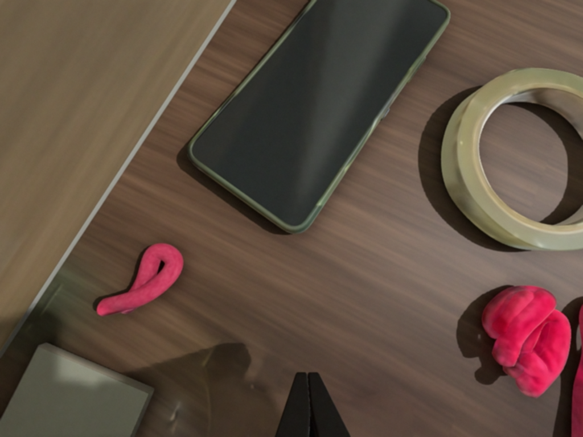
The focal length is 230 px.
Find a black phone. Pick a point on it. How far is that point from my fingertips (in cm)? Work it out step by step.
Where the fingertips would meet: at (306, 381), depth ≈ 8.8 cm
Black phone: at (327, 98), depth ≈ 12.8 cm
Ahead = object depth − fingertip depth = 12.8 − 8.8 = 4.0 cm
Right of the fingertips ≈ 1.4 cm
Down from the fingertips ≈ -12.9 cm
Distance = √(ahead² + right² + down²) = √(4.0² + 1.4² + (-12.9)²) = 13.6 cm
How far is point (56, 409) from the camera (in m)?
0.109
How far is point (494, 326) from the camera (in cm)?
11.1
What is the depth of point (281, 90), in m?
0.129
